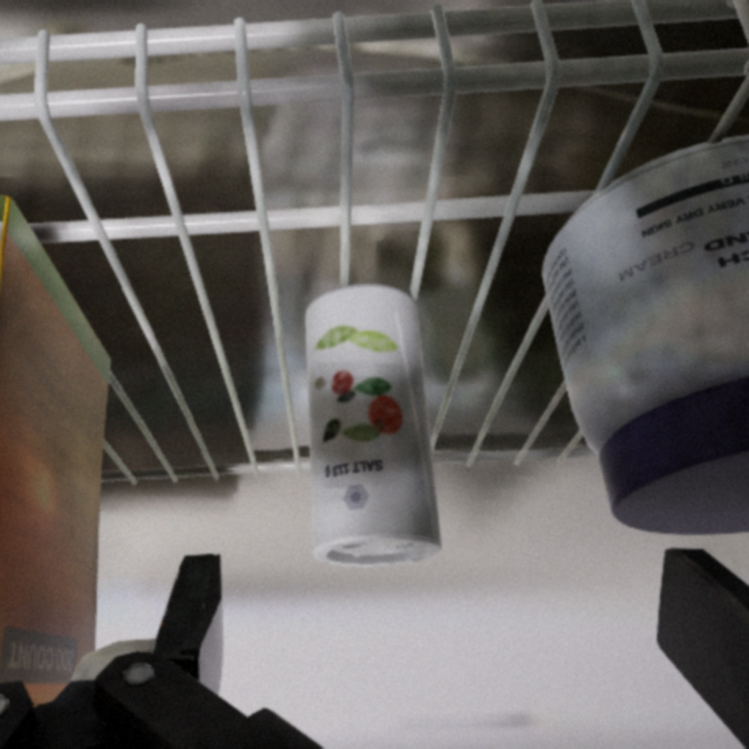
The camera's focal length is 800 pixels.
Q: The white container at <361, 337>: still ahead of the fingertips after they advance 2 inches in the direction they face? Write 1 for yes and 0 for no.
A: 1
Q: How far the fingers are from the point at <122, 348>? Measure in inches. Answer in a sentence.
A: The point at <122, 348> is 15.7 inches away.
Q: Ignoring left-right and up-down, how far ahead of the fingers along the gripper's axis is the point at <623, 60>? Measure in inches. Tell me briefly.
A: Roughly 2.1 inches.
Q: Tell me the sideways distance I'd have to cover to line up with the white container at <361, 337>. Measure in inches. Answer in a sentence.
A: My estimate is 0.2 inches to the left.
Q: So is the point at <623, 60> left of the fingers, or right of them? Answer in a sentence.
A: That's right.
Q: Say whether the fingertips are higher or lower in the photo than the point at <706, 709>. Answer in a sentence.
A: The fingertips are higher in the photo.
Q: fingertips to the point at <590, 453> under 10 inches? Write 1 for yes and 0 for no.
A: 0
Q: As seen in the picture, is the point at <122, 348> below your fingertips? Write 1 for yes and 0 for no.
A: 0.
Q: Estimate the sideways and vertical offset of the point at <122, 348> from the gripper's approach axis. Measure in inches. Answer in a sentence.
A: The sideways and vertical offset from the gripper's axis to the point at <122, 348> is 5.5 inches to the left and 0.9 inches down.
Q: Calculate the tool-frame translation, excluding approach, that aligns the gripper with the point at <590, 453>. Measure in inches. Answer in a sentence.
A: Aligning the claw with the point at <590, 453> in gripper coordinates takes 5.7 inches to the right and 2.7 inches down.
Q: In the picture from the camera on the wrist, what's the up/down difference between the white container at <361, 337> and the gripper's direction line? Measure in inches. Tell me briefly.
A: Just 1.2 inches up.
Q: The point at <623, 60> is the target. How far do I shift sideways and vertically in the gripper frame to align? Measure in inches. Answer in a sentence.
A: It's 2.1 inches to the right and 4.3 inches up.
